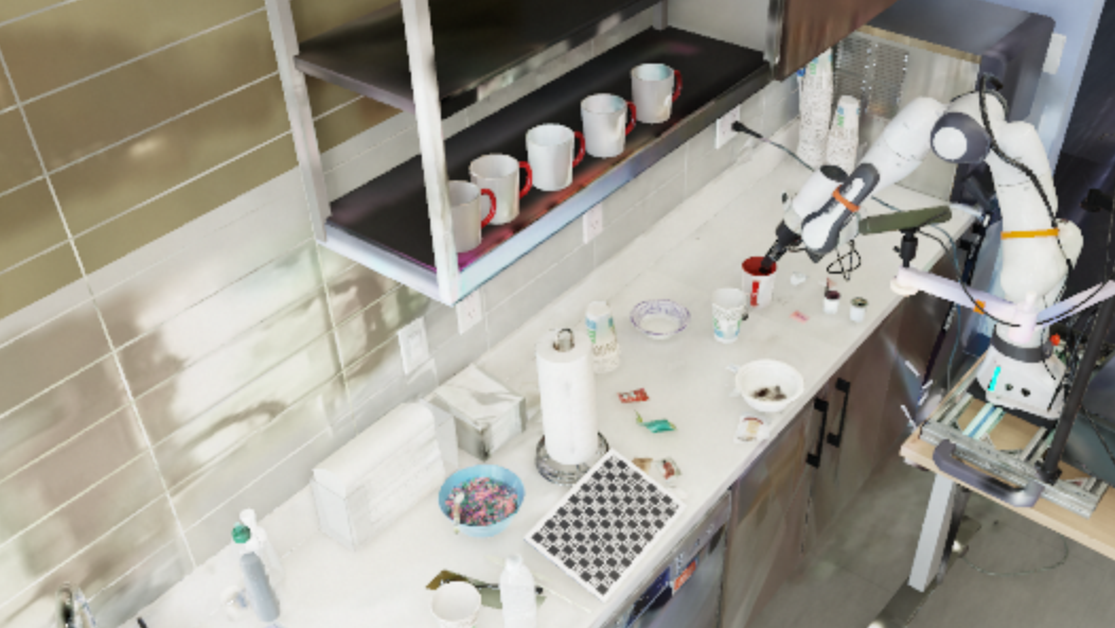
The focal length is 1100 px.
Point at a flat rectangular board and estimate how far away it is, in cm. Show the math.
Position in the image: (636, 506)
Opposite edges: (569, 492), (644, 556)
Span in the image = √((644 − 569)² + (556 − 492)²) = 99 px
Actual span ≈ 19.7 cm
Distance = focal length × actual span / span in the image = 1100 × 19.7 / 99 = 218.9 cm
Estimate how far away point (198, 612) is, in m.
2.033
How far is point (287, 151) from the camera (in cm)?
180.5
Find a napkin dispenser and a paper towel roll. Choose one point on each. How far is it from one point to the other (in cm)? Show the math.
Napkin dispenser: pixel (505, 414), depth ≈ 236.9 cm
Paper towel roll: pixel (560, 408), depth ≈ 221.6 cm
Difference across the image ≈ 12.9 cm
Depth difference = 236.9 − 221.6 = 15.3 cm
Straight-line distance = √(difference across the image² + depth difference²) = √(12.9² + 15.3²) = 20.0 cm
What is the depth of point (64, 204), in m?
1.522
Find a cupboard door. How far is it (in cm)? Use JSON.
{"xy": [914, 346], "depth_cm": 326.3}
